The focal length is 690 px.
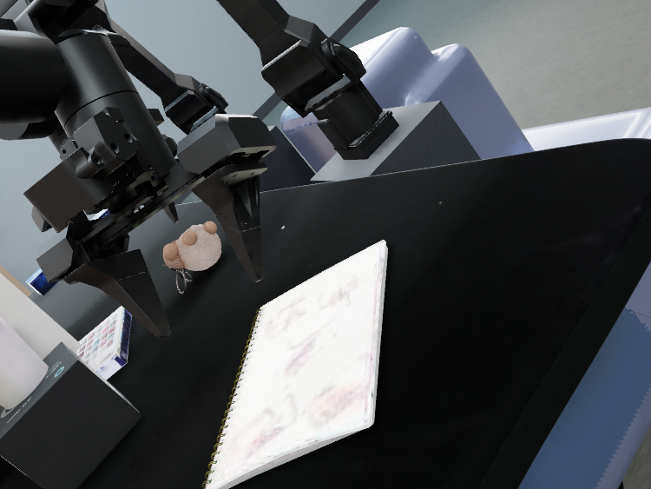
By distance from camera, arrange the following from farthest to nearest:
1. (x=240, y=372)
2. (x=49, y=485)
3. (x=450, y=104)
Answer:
(x=450, y=104), (x=49, y=485), (x=240, y=372)

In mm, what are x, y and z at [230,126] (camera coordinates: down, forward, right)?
(-72, 420, -58)

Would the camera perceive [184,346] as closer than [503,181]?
No

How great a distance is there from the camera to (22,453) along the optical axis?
0.624 meters

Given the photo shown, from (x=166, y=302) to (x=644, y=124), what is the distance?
81.1 centimetres

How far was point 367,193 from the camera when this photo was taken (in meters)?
0.735

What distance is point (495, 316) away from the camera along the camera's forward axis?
1.463ft

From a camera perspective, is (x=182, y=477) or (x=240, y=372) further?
(x=240, y=372)

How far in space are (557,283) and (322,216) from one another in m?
0.372

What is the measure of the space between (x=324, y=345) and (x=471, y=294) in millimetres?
127

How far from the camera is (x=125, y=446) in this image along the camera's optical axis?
2.140 feet

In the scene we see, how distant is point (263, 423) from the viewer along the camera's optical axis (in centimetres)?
51.1

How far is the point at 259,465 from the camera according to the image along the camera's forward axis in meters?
0.478

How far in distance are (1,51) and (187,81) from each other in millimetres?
821

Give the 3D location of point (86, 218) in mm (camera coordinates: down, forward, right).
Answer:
(-30, 805, -279)

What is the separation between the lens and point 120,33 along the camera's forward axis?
1088 millimetres

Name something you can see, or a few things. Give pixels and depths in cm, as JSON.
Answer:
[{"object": "white spiral notebook", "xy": [325, 381], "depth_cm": 50.0}, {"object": "dark grey box", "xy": [97, 417], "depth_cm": 65.5}, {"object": "plush keychain", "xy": [201, 256], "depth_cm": 85.0}]

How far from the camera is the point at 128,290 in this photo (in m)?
0.488
